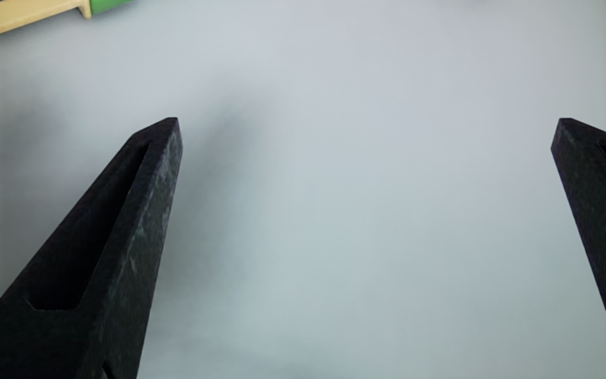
Operator: How far away does the spot at 280,58 sit from the point where this was shot? Use a full sentence.
Robot: The camera sees the spot at 280,58 at a depth of 24.2 centimetres.
Operator: Distance of the spot at 50,374 from camera < 4 centimetres? (Y/N)
Robot: N.
Operator: How much farther than the spot at 63,353 is the spot at 10,31 from the camera? Use a full sentence.
Robot: The depth of the spot at 10,31 exceeds that of the spot at 63,353 by 14.4 centimetres.
Operator: Give me the range from the camera to the spot at 583,129. Use a full sentence.
Robot: The range from the camera to the spot at 583,129 is 11.5 centimetres.
